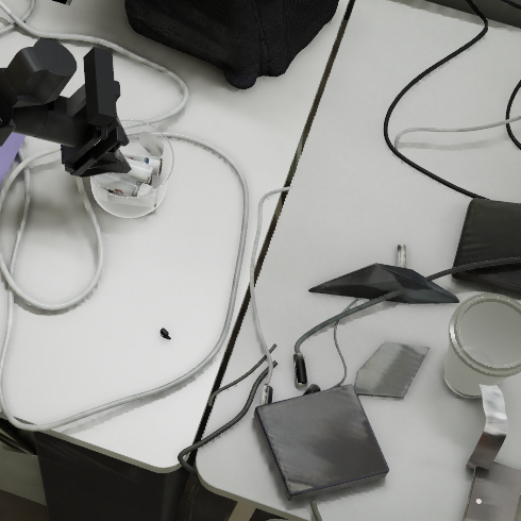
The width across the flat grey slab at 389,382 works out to 0.2 ft.
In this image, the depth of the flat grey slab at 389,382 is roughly 5.9 ft.
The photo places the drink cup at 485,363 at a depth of 5.4 ft.
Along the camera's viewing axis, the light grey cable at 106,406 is 5.8 ft out.
